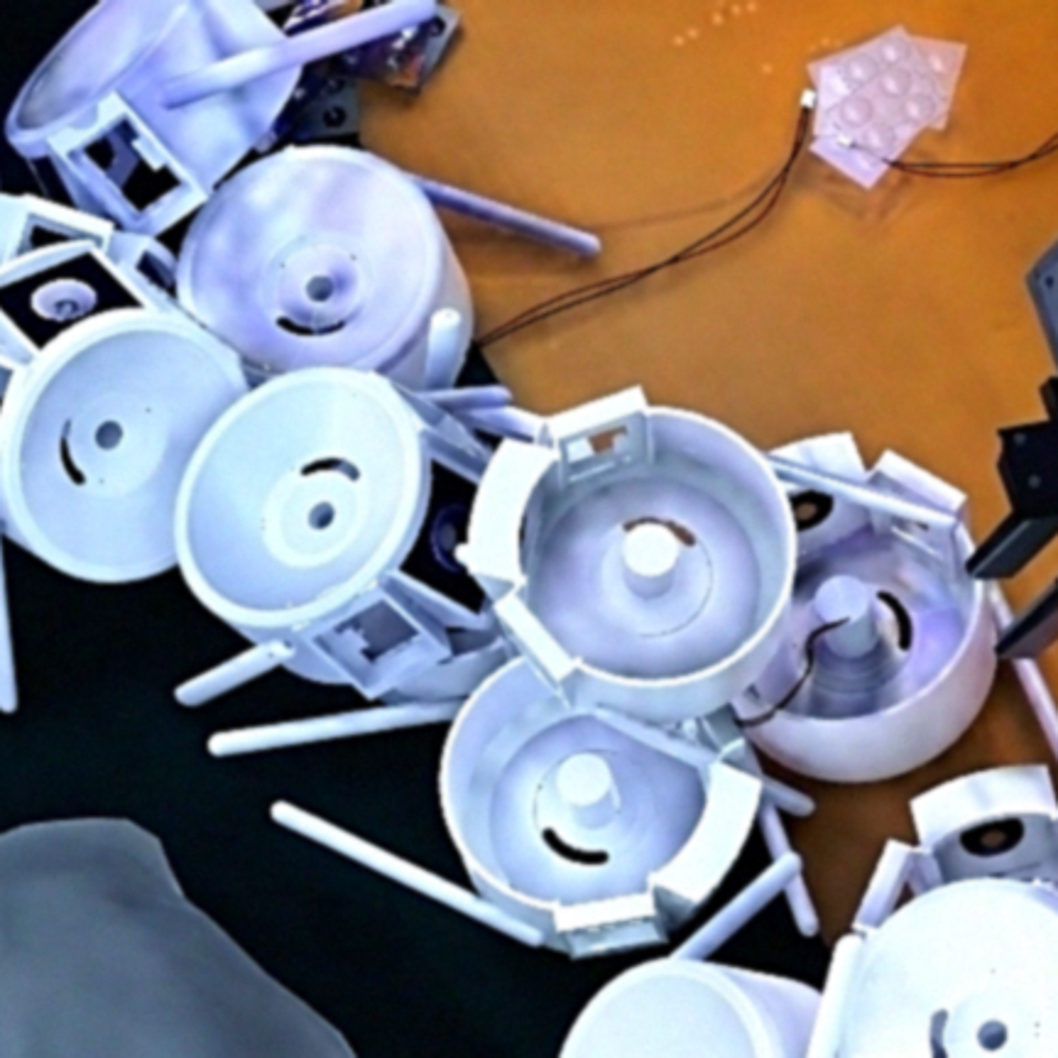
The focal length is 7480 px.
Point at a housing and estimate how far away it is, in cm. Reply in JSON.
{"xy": [300, 530], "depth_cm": 254.9}
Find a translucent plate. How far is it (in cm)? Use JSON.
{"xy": [882, 116], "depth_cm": 265.4}
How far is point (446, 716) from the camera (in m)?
2.581
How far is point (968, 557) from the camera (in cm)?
256.1
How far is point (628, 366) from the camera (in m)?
2.651
